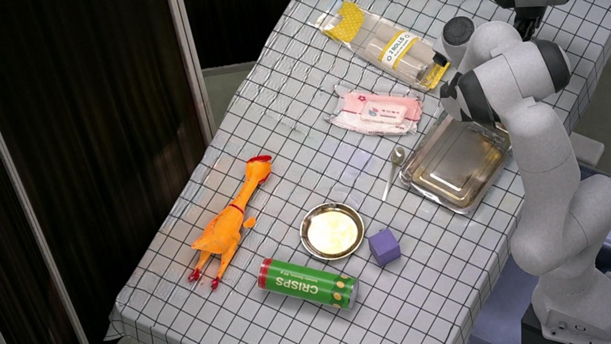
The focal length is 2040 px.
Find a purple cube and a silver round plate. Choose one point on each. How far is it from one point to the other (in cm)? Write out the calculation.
Purple cube: at (383, 241), depth: about 434.7 cm
Silver round plate: at (339, 228), depth: about 443.2 cm
Difference in the image plane: about 9.7 cm
Depth difference = 443.2 - 434.7 = 8.5 cm
Distance = sqrt(difference in the image plane^2 + depth difference^2) = sqrt(9.7^2 + 8.5^2) = 12.9 cm
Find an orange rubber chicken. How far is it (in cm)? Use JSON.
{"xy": [225, 231], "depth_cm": 439.0}
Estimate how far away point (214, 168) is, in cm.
454.2
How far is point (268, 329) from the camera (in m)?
4.32
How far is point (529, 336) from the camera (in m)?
4.33
